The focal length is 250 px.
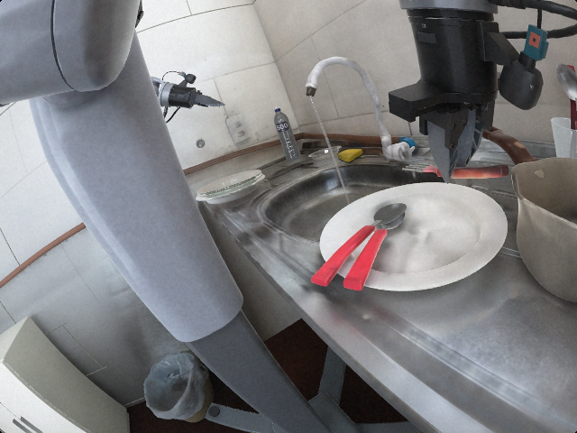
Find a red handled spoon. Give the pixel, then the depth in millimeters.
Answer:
(345, 251), 245 millimeters

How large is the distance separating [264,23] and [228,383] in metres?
1.295

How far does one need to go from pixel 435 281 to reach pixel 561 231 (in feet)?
0.388

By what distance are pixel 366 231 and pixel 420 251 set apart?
6.9 cm

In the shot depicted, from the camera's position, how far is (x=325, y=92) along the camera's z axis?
842 mm

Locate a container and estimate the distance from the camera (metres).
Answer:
(175,391), 0.931 metres

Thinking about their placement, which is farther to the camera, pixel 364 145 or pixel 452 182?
pixel 364 145

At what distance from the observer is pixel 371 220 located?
0.344 meters

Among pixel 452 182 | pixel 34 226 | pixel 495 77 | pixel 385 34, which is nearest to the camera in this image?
pixel 495 77

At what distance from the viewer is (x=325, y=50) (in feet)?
2.368

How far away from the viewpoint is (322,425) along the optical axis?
0.534 metres

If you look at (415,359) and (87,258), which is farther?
(87,258)

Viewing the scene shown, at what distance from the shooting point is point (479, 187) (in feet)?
1.085

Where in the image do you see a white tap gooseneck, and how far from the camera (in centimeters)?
[320, 67], 45.9 centimeters

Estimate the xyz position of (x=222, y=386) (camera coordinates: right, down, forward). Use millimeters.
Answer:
(-361, 926, 1097)

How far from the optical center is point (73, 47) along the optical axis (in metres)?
0.063

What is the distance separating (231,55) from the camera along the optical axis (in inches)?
35.89

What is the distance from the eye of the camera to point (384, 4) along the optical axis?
1.449 ft

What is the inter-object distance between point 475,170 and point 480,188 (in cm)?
22.5

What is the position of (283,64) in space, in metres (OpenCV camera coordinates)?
(-0.022, -0.678, 0.963)

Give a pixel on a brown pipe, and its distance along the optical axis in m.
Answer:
[214,161], 0.961 m

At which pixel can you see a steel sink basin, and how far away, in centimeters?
(281, 205), 69.9 centimeters
